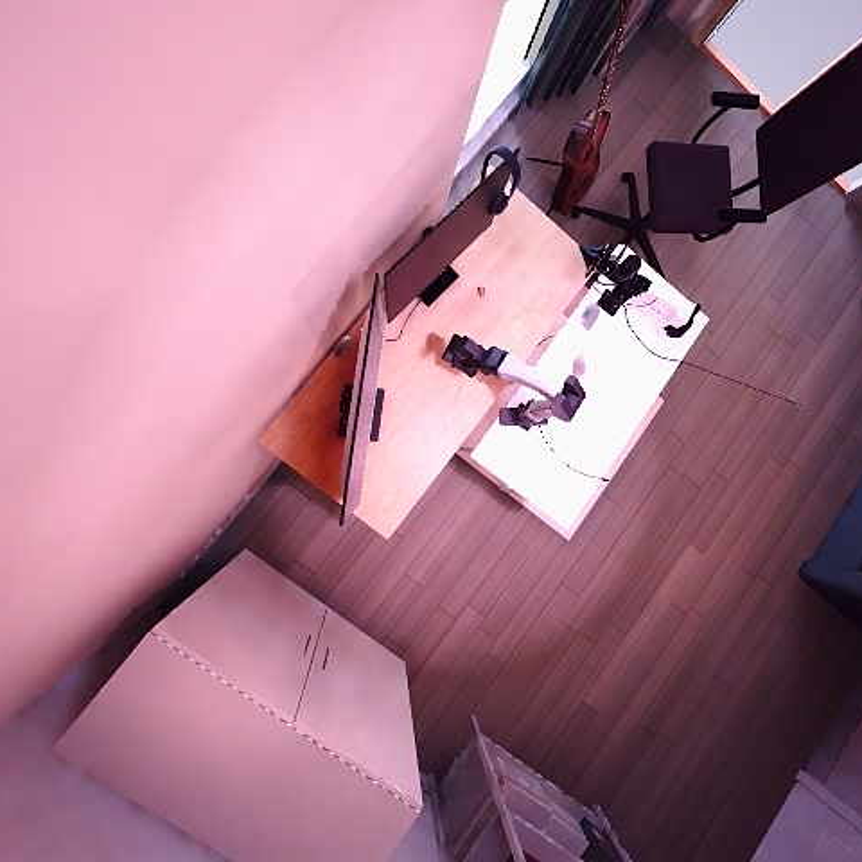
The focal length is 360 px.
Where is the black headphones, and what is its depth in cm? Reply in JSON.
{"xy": [498, 198], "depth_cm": 109.7}
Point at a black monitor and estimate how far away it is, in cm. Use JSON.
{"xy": [412, 272], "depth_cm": 105.4}
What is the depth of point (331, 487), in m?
1.319
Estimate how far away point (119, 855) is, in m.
1.016
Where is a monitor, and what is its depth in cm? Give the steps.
Location: (354, 433)
Opposite edges: (344, 524), (379, 280)
Apparent span = √((379 − 344)² + (524 − 280)²) = 246 px
True span ≈ 60.4 cm
Distance from the camera = focal length × true span ÷ apparent span = 360 × 60.4 ÷ 246 = 88.4 cm
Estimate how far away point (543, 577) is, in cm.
220.1
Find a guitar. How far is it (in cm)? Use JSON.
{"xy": [579, 180], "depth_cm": 204.1}
